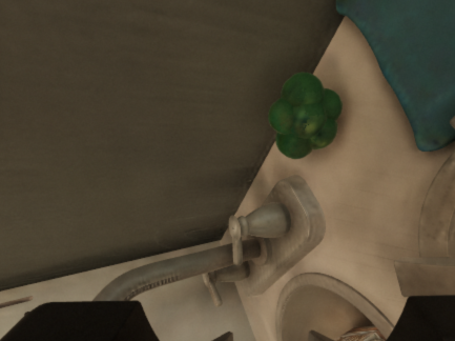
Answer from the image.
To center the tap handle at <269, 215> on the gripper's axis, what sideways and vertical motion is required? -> Right 1 mm, then up 38 mm
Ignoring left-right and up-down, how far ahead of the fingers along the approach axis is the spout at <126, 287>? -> 36 mm
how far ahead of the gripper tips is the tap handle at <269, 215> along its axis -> 73 mm
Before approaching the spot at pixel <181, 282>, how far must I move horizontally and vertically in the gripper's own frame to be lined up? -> Left 103 mm, then down 91 mm
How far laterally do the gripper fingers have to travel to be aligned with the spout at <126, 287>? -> Left 96 mm
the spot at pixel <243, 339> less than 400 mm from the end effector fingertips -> Yes
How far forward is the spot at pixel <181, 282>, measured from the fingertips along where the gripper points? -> 150 mm
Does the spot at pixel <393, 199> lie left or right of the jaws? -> Right
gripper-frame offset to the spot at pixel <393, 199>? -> Right 70 mm, then up 69 mm, then forward 31 mm
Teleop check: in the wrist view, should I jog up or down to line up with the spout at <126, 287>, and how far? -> Up 3 mm
